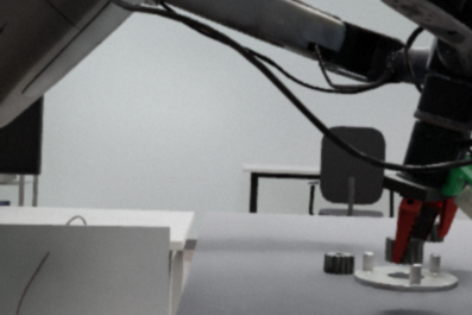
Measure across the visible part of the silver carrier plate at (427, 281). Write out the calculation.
Actual span ≈ 12.6 cm
Opposite edges: (355, 271), (445, 273)
Span in the image = √((445 − 355)² + (273 − 271)²) = 90 px
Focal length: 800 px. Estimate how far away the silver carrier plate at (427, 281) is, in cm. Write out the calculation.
Distance = focal length × actual span / span in the image = 800 × 12.6 / 90 = 112.0 cm
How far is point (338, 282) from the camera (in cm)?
104.4
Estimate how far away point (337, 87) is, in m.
1.275
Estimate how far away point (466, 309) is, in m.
0.915
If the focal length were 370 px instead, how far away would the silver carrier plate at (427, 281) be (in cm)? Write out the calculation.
Distance = focal length × actual span / span in the image = 370 × 12.6 / 90 = 51.8 cm
